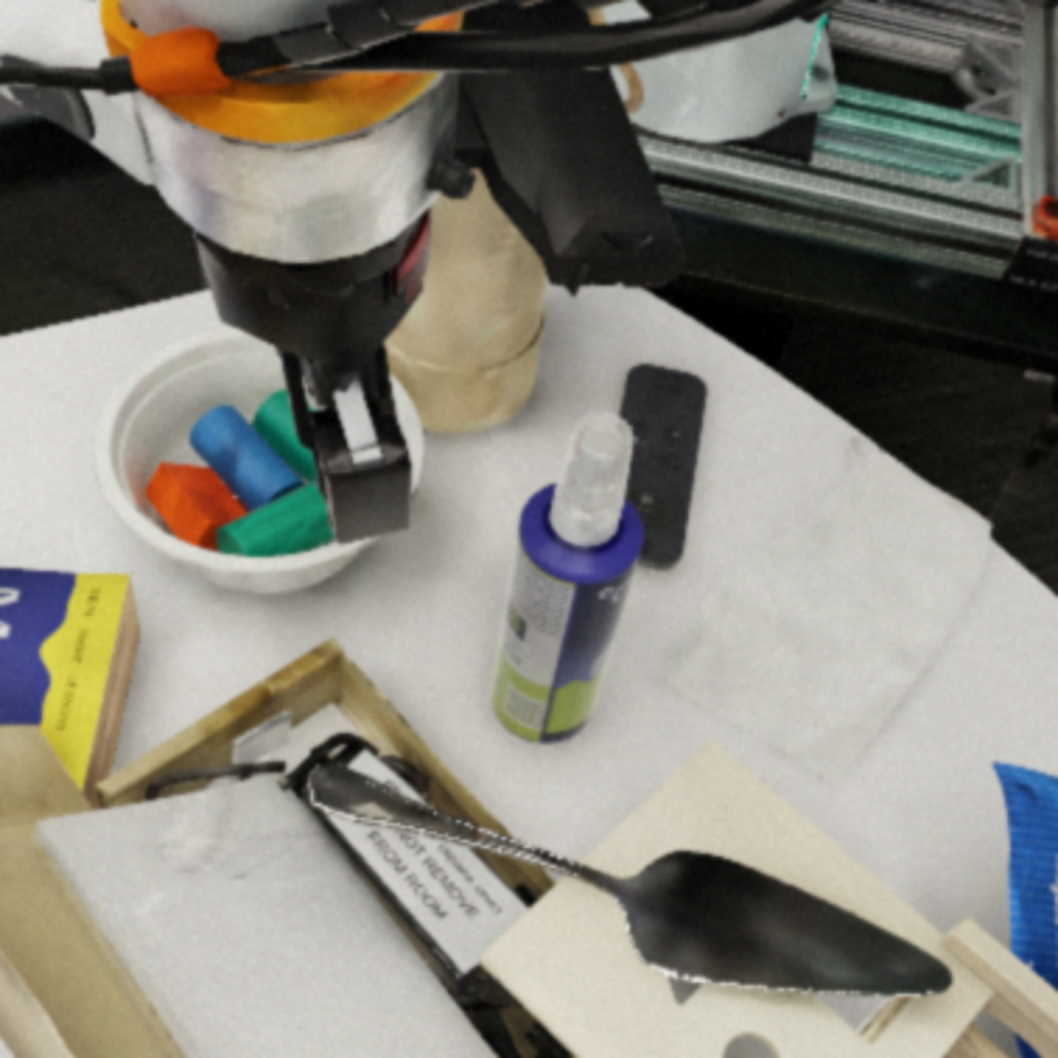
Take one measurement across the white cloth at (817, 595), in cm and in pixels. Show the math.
Real span ≈ 10.8 cm
Edges: (754, 548), (920, 672)
Span in pixels = sqrt((920 - 754)^2 + (672 - 548)^2) = 207 px
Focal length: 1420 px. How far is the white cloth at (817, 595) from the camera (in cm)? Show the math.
Depth = focal length * real span / span in pixels = 1420 * 10.8 / 207 = 74.1 cm
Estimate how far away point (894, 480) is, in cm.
79.1
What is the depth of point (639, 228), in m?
0.40
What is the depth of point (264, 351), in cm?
72.2
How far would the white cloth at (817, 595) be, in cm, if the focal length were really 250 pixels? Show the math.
Depth = focal length * real span / span in pixels = 250 * 10.8 / 207 = 13.0 cm
